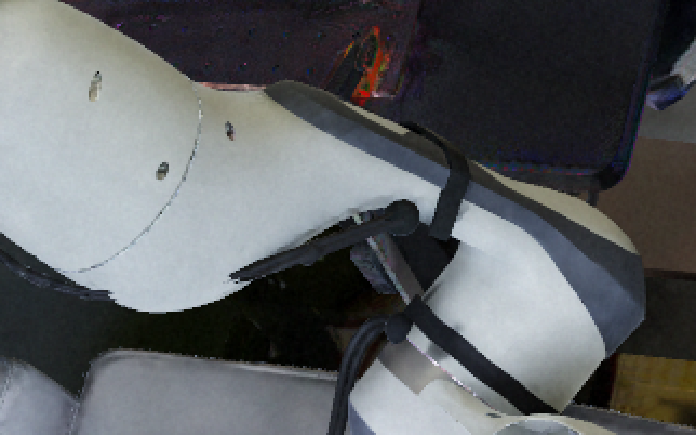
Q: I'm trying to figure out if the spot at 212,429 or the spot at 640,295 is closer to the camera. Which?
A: The spot at 640,295
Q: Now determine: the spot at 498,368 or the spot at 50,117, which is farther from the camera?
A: The spot at 498,368
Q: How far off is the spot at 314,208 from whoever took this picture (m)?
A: About 1.29 m
